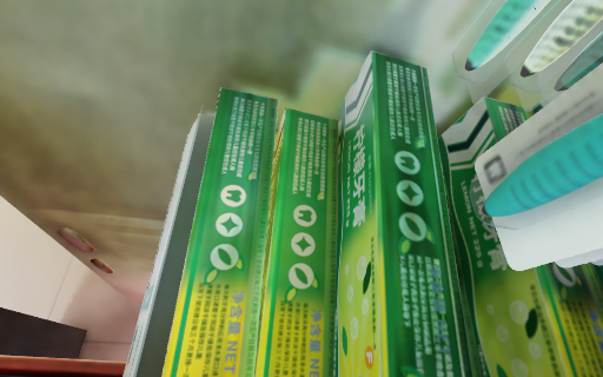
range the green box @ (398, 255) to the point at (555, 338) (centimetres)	9
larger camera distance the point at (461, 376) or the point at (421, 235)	point at (421, 235)
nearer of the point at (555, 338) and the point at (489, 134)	point at (555, 338)
